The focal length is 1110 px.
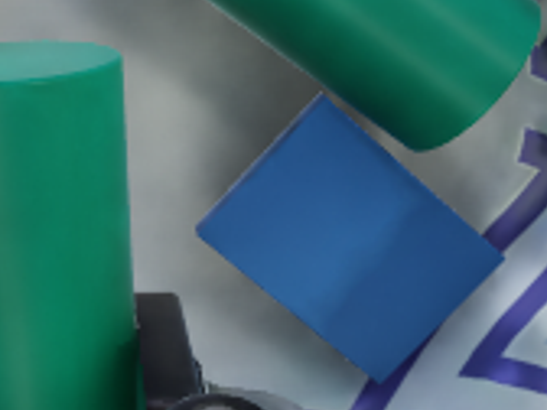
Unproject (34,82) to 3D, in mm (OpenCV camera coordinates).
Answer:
(-27, -14, 123)

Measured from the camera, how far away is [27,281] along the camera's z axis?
130 millimetres

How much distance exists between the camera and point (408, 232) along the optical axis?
7.17 inches

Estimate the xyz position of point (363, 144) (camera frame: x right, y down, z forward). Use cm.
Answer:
(1.3, -0.9, 17.5)

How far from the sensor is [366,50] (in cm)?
16.1

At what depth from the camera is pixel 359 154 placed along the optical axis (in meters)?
0.175

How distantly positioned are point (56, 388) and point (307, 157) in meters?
0.058

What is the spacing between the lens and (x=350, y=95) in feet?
0.559

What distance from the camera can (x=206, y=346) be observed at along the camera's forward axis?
196mm

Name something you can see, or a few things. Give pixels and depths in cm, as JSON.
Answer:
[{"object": "round green block", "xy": [34, 359], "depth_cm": 13.3}, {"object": "small blue block", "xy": [369, 232], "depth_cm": 18.0}]

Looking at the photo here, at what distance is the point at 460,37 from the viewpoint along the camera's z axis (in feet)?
0.530

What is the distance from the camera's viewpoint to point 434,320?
0.189 metres
